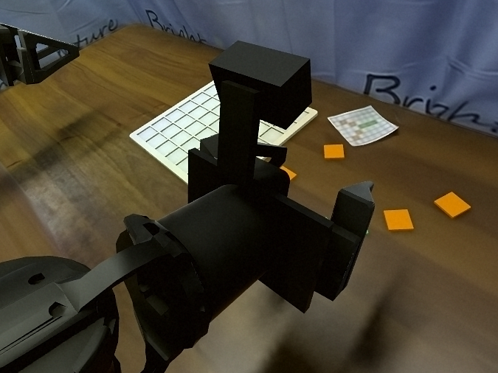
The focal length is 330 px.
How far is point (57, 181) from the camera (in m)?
0.519
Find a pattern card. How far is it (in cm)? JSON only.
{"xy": [372, 124], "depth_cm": 48.4}
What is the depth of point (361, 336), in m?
0.299
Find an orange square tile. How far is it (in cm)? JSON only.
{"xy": [403, 223], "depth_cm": 36.5}
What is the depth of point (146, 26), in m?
0.907
